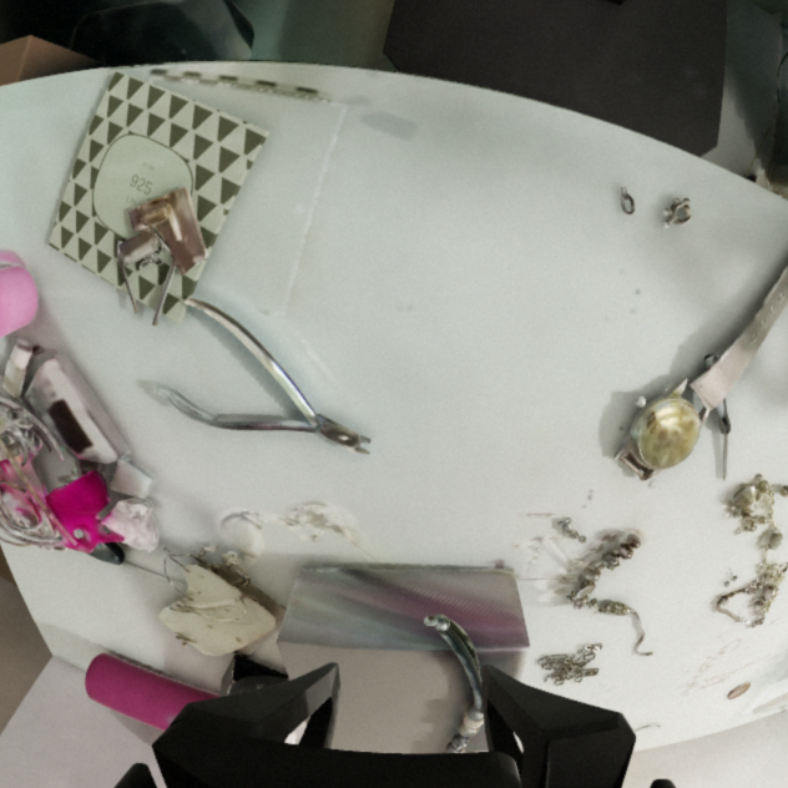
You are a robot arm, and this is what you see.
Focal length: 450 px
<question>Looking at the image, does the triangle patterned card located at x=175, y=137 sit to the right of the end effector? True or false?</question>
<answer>False</answer>
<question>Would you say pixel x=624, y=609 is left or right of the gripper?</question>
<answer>Confirmed: right.</answer>
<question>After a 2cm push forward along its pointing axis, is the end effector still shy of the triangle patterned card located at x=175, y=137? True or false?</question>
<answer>False</answer>
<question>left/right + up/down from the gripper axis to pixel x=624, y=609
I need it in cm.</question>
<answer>To line the gripper up with pixel x=624, y=609 in its own frame, it should move 12.8cm to the right and 3.1cm down.</answer>
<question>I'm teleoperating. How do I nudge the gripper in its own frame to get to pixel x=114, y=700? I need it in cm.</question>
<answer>Go 24.3cm to the left, 14.8cm down and 10.8cm forward.</answer>
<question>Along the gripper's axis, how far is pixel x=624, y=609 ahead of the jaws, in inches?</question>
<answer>4.0in from the fingertips.</answer>
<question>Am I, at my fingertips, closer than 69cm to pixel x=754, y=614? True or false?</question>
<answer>True</answer>
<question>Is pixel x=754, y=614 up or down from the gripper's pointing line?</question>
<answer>Shift down.</answer>
